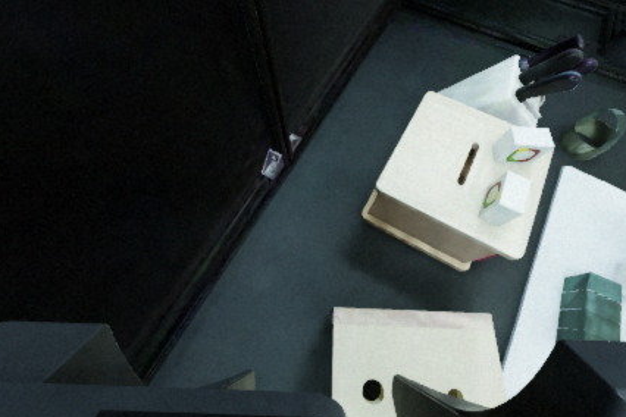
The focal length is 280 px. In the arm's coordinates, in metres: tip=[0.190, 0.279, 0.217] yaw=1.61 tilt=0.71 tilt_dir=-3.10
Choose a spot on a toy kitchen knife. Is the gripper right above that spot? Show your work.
Toy kitchen knife: pixel (565, 63)
Spot straight below the gripper: (323, 343)
Gap right in the picture: about 0.242 m
Gap up in the picture: about 0.273 m
Picture right, in the arm's axes = (cos(yaw), sin(yaw)) = (cos(1.61), sin(1.61)) = (-0.039, 0.999)
Picture up, in the arm's axes = (-sin(yaw), cos(yaw)) = (-0.999, -0.039)
Move = gap right * picture right + gap up * picture up = 0.242 * (-0.039, 0.999) + 0.273 * (-0.999, -0.039) = (-0.282, 0.231) m
Goal = tip + move = (0.190, 0.279) + (-0.282, 0.231) = (-0.092, 0.510) m
Length of the move = sqrt((-0.282)^2 + 0.231^2) = 0.365 m
Lined up (within 0.02 m)? 0.365 >= 0.02, so no
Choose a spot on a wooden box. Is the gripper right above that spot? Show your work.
Wooden box: pixel (444, 163)
Spot straight below the gripper: (323, 343)
Gap right in the picture: about 0.123 m
Gap up in the picture: about 0.179 m
Picture right, in the arm's axes = (cos(yaw), sin(yaw)) = (cos(1.61), sin(1.61)) = (-0.039, 0.999)
Picture up, in the arm's axes = (-sin(yaw), cos(yaw)) = (-0.999, -0.039)
Move = gap right * picture right + gap up * picture up = 0.123 * (-0.039, 0.999) + 0.179 * (-0.999, -0.039) = (-0.184, 0.116) m
Goal = tip + move = (0.190, 0.279) + (-0.184, 0.116) = (0.006, 0.395) m
Length of the move = sqrt((-0.184)^2 + 0.116^2) = 0.218 m
Lined up (within 0.02 m)? 0.218 >= 0.02, so no
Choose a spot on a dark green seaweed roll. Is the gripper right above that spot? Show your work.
Dark green seaweed roll: pixel (585, 281)
Spot straight below the gripper: (323, 343)
Gap right in the picture: about 0.293 m
Gap up in the picture: about 0.073 m
Picture right, in the arm's axes = (cos(yaw), sin(yaw)) = (cos(1.61), sin(1.61)) = (-0.039, 0.999)
Picture up, in the arm's axes = (-sin(yaw), cos(yaw)) = (-0.999, -0.039)
Move = gap right * picture right + gap up * picture up = 0.293 * (-0.039, 0.999) + 0.073 * (-0.999, -0.039) = (-0.084, 0.290) m
Goal = tip + move = (0.190, 0.279) + (-0.084, 0.290) = (0.106, 0.569) m
Length of the move = sqrt((-0.084)^2 + 0.290^2) = 0.302 m
Lined up (within 0.02 m)? 0.302 >= 0.02, so no
